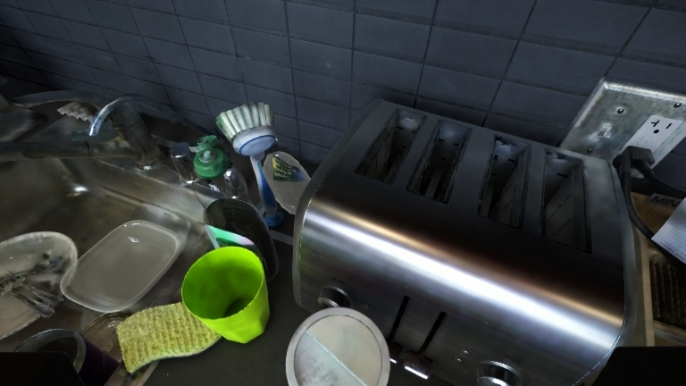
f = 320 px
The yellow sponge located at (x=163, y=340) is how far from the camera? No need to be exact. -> About 39 centimeters.
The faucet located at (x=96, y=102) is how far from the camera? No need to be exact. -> About 48 centimeters.
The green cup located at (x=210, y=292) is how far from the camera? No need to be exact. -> About 39 centimeters.
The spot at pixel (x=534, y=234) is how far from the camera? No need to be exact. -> About 27 centimeters.
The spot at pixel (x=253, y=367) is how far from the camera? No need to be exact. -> About 39 centimeters.
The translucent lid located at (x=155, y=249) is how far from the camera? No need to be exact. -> About 61 centimeters.
